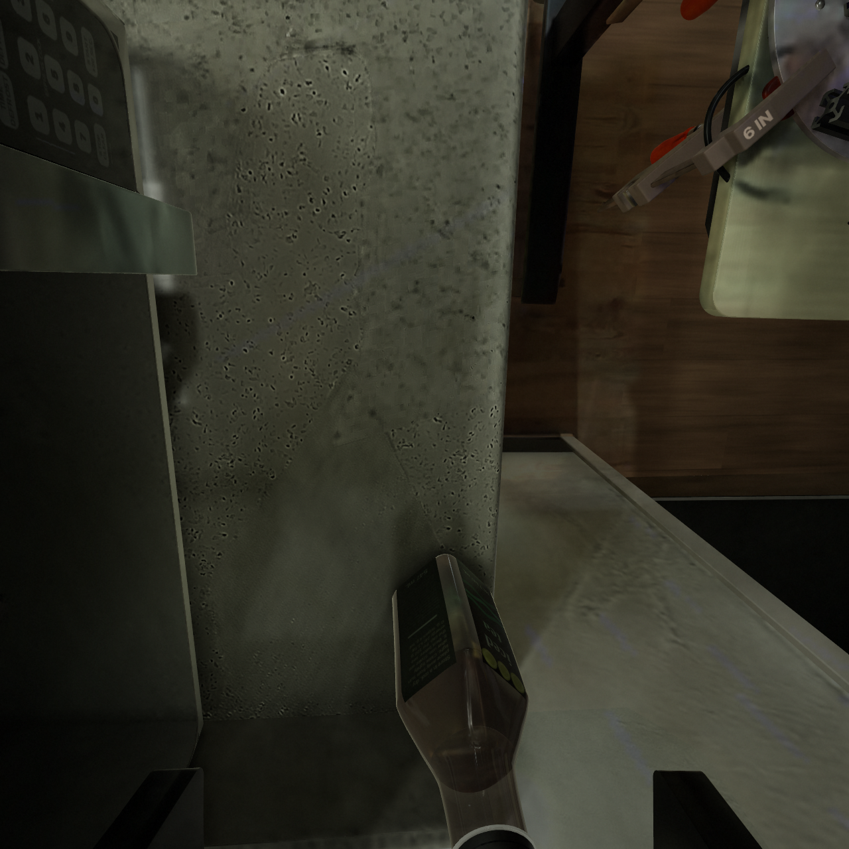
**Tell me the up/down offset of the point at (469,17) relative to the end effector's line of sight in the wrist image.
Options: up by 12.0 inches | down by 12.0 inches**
up by 12.0 inches

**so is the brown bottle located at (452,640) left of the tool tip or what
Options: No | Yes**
No

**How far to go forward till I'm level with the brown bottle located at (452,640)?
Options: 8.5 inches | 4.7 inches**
8.5 inches

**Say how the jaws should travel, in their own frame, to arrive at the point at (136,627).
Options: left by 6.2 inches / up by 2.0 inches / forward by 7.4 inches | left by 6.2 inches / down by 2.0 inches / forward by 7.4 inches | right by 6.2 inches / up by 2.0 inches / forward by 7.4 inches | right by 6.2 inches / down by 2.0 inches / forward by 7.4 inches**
left by 6.2 inches / down by 2.0 inches / forward by 7.4 inches

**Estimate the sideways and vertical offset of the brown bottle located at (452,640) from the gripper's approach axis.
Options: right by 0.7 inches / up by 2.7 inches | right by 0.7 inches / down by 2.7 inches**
right by 0.7 inches / down by 2.7 inches

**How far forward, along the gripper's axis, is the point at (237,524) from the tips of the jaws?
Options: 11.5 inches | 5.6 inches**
11.5 inches

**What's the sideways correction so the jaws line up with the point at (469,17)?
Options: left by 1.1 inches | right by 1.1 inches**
right by 1.1 inches

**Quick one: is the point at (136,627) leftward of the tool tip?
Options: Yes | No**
Yes

